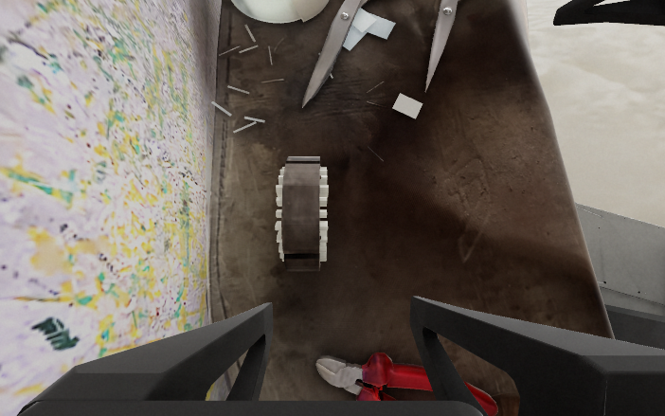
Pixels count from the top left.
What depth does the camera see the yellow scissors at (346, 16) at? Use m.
0.306
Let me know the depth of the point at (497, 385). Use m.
0.257
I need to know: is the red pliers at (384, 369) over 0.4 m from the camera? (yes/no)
No
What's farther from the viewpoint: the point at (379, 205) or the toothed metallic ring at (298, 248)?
point at (379, 205)
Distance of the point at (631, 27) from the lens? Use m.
0.903
